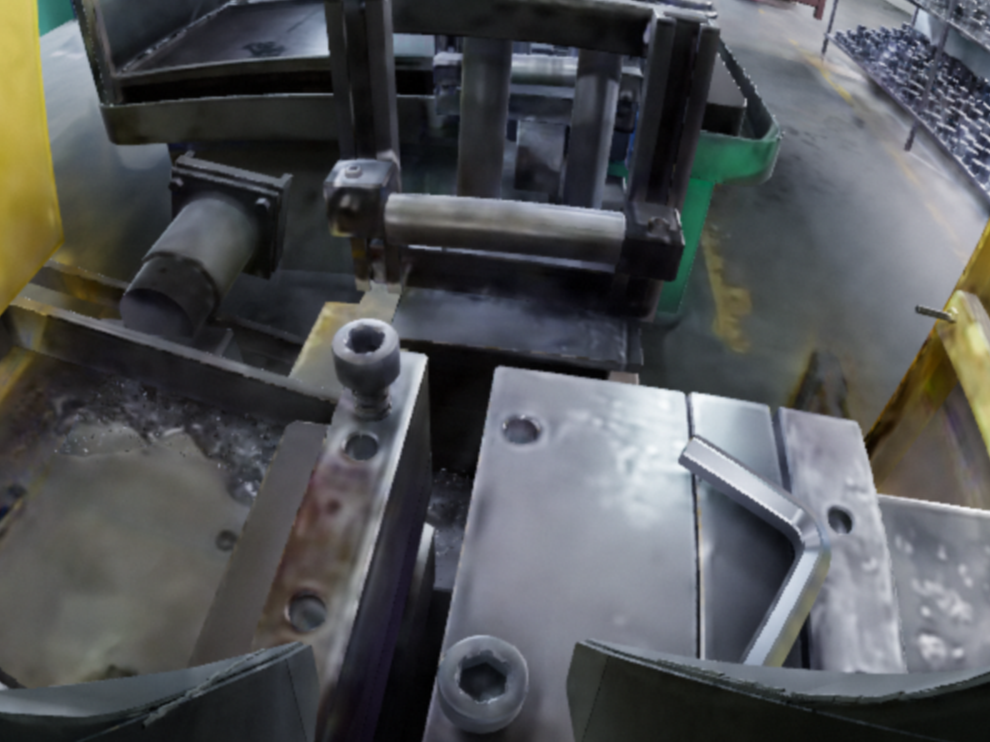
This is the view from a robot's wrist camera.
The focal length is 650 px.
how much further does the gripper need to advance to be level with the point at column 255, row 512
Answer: 8.4 centimeters
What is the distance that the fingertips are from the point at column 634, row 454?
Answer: 8.0 centimeters
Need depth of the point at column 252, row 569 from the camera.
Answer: 17.7 centimeters
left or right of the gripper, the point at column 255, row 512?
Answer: left
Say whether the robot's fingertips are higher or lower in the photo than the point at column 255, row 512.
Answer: lower
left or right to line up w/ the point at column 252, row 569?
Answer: left
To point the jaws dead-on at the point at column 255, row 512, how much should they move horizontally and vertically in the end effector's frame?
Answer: 5.4 centimeters to the left and 3.7 centimeters down
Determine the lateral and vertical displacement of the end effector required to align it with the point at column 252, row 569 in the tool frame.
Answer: 5.2 centimeters to the left and 4.4 centimeters down
